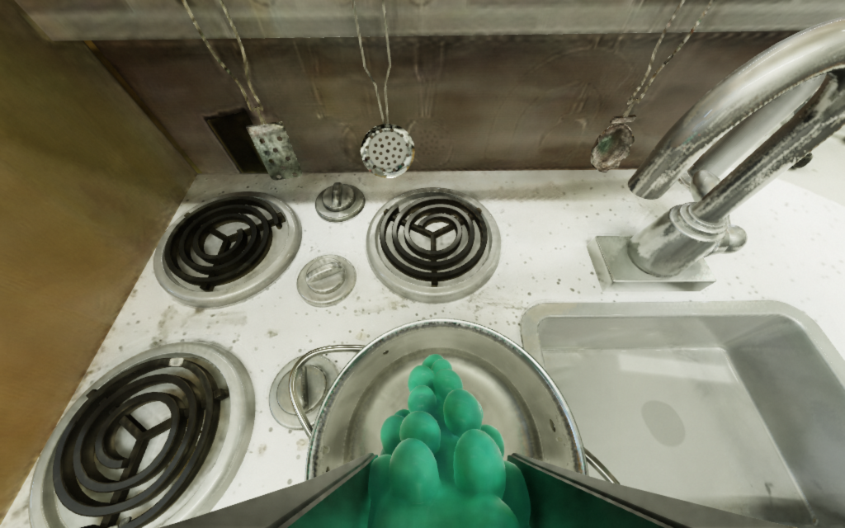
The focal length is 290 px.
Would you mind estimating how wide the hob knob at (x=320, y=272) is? 3.5 cm
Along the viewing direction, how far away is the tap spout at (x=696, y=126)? 13.1 cm
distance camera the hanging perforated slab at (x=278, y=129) 23.7 cm
